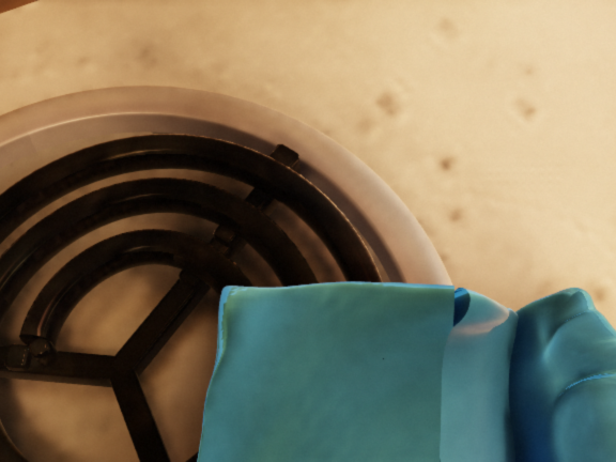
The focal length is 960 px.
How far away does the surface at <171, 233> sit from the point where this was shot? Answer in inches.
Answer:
around 7 in
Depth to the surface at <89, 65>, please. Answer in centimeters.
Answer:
around 23 cm
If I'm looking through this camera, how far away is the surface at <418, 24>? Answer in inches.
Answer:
around 9 in
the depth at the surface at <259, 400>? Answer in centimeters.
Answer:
around 14 cm
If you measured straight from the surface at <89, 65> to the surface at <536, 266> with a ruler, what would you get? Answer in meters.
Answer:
around 0.11 m
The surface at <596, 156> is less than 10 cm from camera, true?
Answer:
no
